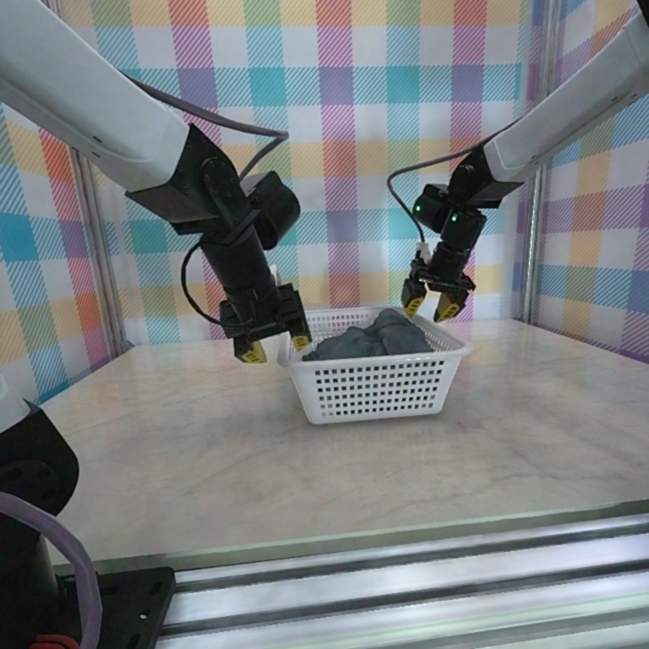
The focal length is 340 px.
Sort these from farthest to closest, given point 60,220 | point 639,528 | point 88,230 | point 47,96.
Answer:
point 88,230 → point 60,220 → point 639,528 → point 47,96

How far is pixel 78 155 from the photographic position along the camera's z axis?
82.9 cm

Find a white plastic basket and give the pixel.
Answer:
[318, 412]

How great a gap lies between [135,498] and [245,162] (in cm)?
81.2

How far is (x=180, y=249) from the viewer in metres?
0.925

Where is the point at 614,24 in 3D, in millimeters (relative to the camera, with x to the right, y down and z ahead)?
(625, -647, 728)

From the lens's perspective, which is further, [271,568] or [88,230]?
[88,230]

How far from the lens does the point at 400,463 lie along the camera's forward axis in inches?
15.20

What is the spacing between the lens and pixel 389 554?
0.275 m

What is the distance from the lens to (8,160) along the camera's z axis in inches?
25.06

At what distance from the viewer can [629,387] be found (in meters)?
0.541

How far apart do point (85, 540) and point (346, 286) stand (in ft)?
2.623

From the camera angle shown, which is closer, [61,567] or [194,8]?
[61,567]

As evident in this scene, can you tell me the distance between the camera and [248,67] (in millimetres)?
845

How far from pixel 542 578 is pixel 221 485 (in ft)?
0.976

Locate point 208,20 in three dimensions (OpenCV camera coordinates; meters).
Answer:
(-0.280, -0.732, 0.815)

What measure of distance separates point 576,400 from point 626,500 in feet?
0.719

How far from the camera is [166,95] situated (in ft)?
0.836
